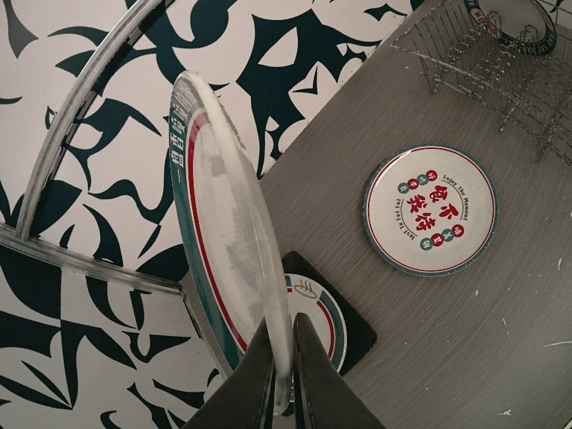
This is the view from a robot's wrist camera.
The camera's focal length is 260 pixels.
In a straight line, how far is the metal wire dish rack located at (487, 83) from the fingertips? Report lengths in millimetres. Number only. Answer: 358
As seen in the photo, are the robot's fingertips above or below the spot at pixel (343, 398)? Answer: above
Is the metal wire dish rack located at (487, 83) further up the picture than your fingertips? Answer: yes
